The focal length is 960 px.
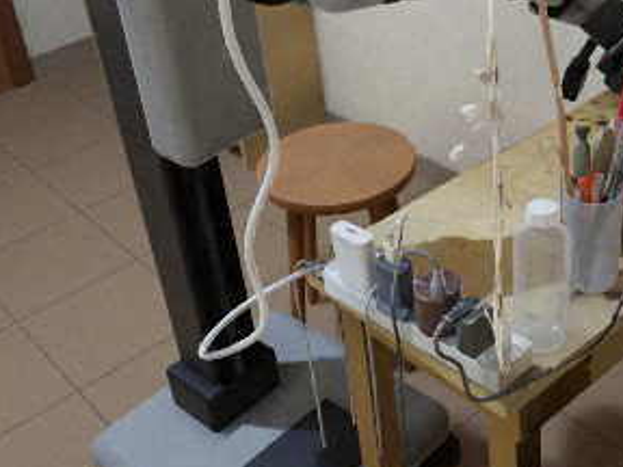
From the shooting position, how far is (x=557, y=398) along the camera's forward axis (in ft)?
3.303

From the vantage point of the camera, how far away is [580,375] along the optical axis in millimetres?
1029

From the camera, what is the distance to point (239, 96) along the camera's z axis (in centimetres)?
131.3

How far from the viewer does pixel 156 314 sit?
2311mm

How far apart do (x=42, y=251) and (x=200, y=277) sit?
1.179 m

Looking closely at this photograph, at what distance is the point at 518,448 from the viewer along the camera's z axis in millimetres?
979

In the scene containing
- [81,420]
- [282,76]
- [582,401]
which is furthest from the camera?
[282,76]

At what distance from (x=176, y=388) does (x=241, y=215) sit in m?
0.936

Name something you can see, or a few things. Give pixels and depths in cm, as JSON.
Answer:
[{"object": "white charger block", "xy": [345, 234], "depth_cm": 100.6}, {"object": "translucent tool cup", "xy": [604, 249], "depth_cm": 99.6}]

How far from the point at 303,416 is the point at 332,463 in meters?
0.123

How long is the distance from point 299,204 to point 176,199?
1.225 ft

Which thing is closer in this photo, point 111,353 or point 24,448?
point 24,448

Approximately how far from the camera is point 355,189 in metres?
1.802

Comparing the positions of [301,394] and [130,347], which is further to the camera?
[130,347]

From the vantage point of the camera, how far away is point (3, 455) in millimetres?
2007

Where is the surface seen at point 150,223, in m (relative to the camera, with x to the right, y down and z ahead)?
(-0.257, -0.017, 1.554)

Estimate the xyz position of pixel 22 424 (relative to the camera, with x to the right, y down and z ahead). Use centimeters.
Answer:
(-59.9, 39.5, 207.0)

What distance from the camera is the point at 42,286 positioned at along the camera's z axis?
2.466 m
